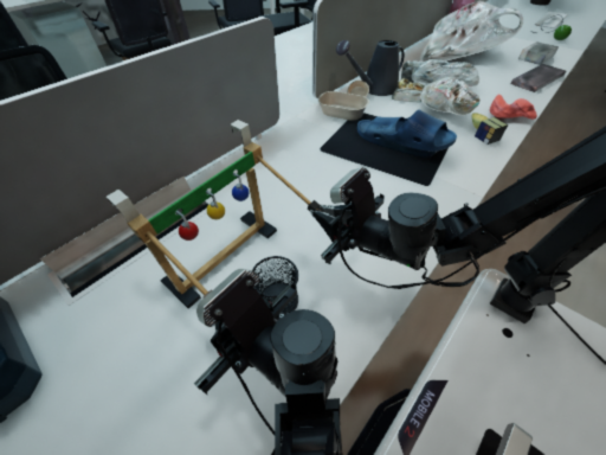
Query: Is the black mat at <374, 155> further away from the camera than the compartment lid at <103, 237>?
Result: Yes.
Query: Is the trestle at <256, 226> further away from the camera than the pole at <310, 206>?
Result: Yes.
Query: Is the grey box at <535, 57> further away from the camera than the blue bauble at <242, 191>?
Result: Yes.
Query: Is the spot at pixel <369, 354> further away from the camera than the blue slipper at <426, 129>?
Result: No.
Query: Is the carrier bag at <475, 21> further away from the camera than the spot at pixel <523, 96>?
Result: Yes.
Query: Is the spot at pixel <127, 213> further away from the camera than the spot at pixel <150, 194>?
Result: No.
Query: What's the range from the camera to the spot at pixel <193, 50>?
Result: ~70.6 cm.
